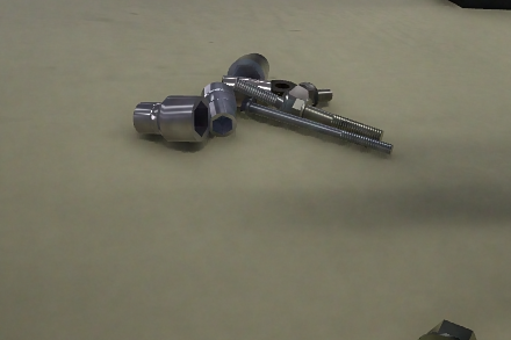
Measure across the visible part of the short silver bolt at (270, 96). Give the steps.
Actual span ≈ 2.6 cm
Opposite edges: (234, 84), (293, 104)
Span in the image = √((293 - 234)² + (104 - 84)²) = 62 px
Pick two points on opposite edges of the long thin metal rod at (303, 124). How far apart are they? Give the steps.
Actual span ≈ 6.6 cm
Opposite edges: (241, 104), (391, 154)
Span in the image = √((391 - 241)² + (154 - 104)²) = 158 px
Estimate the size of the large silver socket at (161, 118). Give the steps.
Actual span ≈ 2.8 cm
Opposite edges: (133, 118), (211, 118)
Span in the image = 211 - 133 = 78 px
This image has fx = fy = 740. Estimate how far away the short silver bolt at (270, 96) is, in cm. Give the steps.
Distance = focal length × actual span / span in the image = 740 × 2.6 / 62 = 31.0 cm
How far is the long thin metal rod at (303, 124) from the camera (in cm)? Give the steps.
Distance = focal length × actual span / span in the image = 740 × 6.6 / 158 = 30.9 cm
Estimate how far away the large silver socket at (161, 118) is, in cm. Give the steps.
Distance = focal length × actual span / span in the image = 740 × 2.8 / 78 = 26.6 cm
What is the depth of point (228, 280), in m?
0.204
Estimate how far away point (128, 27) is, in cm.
40.2
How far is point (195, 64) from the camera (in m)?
0.362
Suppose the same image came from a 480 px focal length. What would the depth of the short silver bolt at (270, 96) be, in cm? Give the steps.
Distance = focal length × actual span / span in the image = 480 × 2.6 / 62 = 20.1 cm
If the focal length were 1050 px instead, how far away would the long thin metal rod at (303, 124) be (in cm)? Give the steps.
Distance = focal length × actual span / span in the image = 1050 × 6.6 / 158 = 43.9 cm
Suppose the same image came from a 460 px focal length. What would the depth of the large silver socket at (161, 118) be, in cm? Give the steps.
Distance = focal length × actual span / span in the image = 460 × 2.8 / 78 = 16.5 cm
